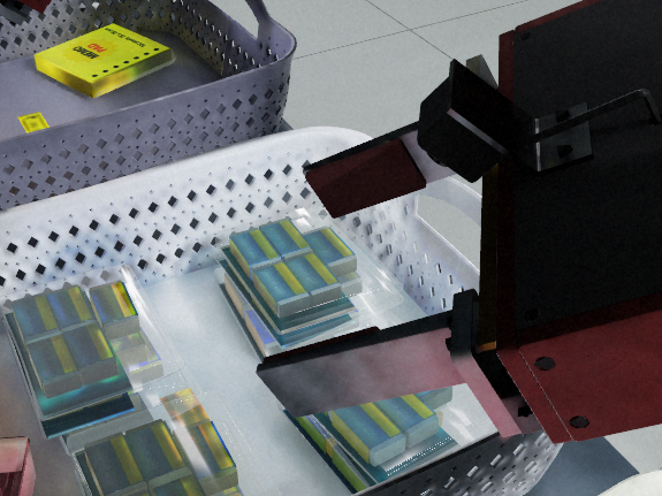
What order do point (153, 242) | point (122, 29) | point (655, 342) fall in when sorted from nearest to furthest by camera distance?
1. point (655, 342)
2. point (153, 242)
3. point (122, 29)

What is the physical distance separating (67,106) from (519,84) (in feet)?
1.694

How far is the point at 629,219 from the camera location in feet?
0.921

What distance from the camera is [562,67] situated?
349 mm

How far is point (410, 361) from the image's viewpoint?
1.026ft

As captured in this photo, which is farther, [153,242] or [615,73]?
[153,242]

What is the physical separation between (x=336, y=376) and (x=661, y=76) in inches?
5.35

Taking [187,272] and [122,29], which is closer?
[187,272]

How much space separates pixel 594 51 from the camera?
34.6 centimetres

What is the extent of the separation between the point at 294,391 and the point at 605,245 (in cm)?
11.1

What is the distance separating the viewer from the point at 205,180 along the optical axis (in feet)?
1.989

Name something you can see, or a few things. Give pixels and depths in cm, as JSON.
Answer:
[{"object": "eraser packet", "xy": [88, 350], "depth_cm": 51.8}]

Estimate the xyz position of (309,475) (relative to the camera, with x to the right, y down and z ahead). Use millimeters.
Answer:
(-10, 109, 497)

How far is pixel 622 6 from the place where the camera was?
35.7 centimetres

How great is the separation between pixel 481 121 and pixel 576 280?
6.0 centimetres

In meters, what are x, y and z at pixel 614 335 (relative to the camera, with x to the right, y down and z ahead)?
(0.071, 0.022, 0.260)

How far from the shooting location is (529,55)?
1.197ft

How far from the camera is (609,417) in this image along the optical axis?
0.282 metres
